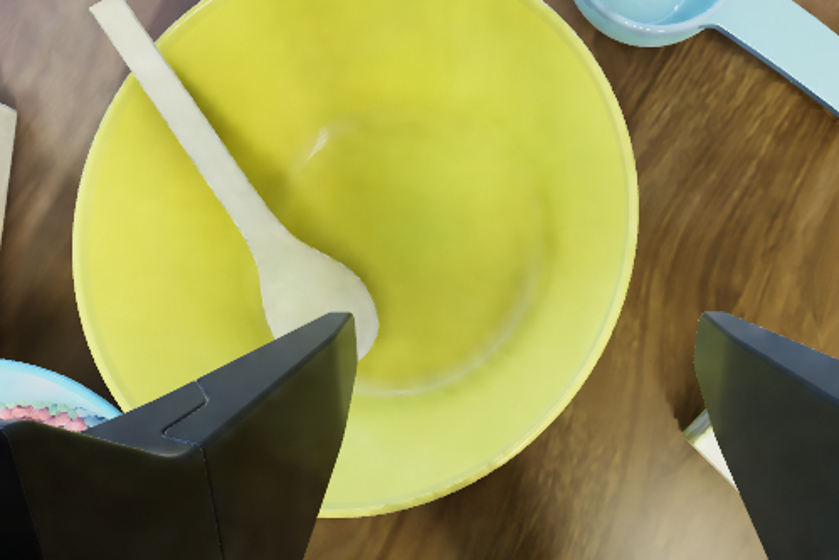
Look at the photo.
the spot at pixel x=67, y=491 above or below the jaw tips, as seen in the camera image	Below
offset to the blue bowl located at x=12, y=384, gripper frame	Left by 16.2 cm / down by 6.3 cm / forward by 8.9 cm
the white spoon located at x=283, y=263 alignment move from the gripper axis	Left by 8.0 cm / down by 3.4 cm
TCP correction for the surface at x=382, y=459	Left by 3.9 cm / down by 7.8 cm
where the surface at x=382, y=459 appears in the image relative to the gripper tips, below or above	Below
